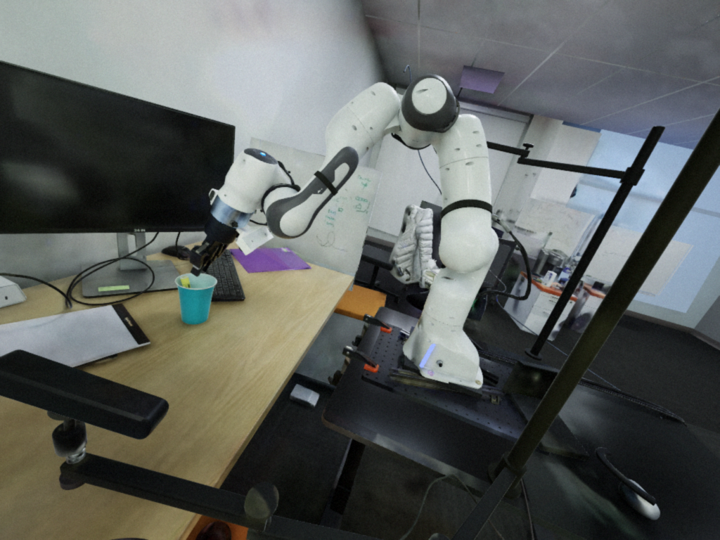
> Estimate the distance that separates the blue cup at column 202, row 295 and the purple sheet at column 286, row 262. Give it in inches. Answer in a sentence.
A straight line from the blue cup at column 202, row 295 to the purple sheet at column 286, row 262 would be 22.9 inches long.
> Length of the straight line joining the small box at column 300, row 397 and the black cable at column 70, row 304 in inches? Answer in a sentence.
As the crow flies, the small box at column 300, row 397 to the black cable at column 70, row 304 is 43.7 inches.
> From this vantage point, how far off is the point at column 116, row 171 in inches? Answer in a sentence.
Along the camera's viewing axis, the point at column 116, row 171 is 28.7 inches out.
